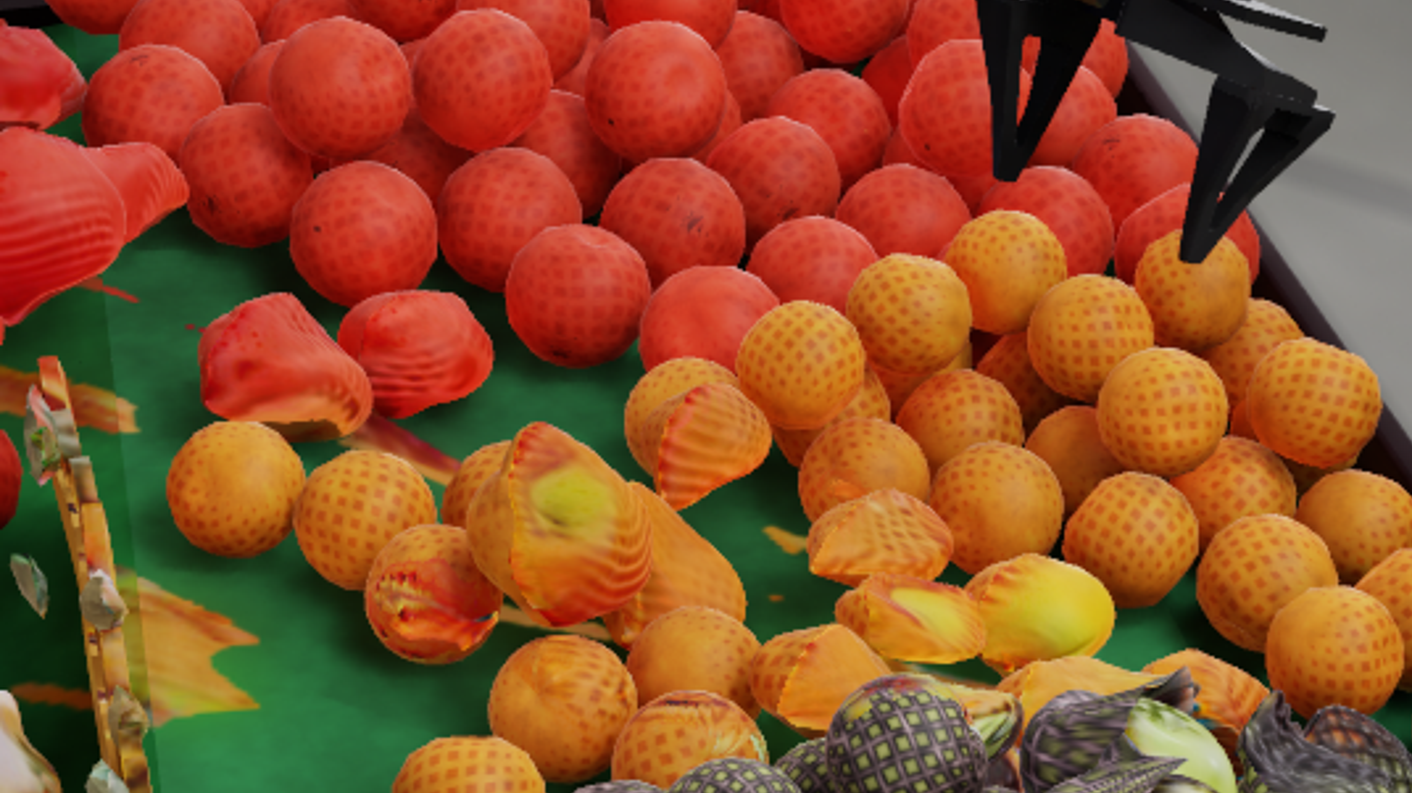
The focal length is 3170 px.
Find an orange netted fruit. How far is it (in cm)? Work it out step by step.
Position in the image: (565, 562)
Edges: (497, 471), (629, 603)
Size in pixels = sqrt((629 - 497)^2 + (603 - 471)^2) = 187 px
Actual size: about 8.8 cm
Depth = focal length * actual size / size in pixels = 3170 * 8.8 / 187 = 149.2 cm
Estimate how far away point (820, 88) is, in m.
1.946
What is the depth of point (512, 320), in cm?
177.2
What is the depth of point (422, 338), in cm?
170.3
